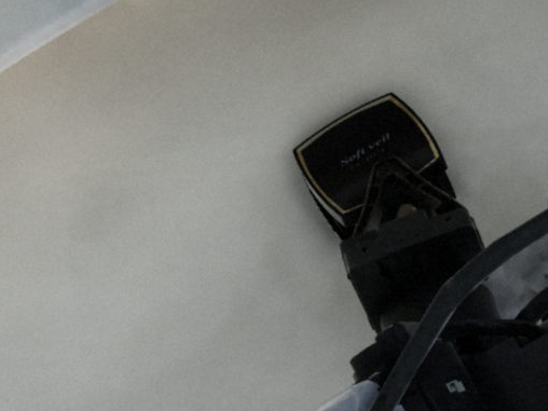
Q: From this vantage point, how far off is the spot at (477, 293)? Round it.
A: 1.5 m
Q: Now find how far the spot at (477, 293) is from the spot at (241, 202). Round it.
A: 0.2 m
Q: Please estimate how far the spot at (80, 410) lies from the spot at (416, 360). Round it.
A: 0.3 m
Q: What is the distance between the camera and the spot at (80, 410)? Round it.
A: 1.6 m
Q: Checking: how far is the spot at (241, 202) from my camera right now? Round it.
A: 1.6 m
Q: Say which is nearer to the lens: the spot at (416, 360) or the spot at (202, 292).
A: the spot at (416, 360)
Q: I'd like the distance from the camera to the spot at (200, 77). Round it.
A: 1.6 m
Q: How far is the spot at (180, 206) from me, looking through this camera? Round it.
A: 1.6 m
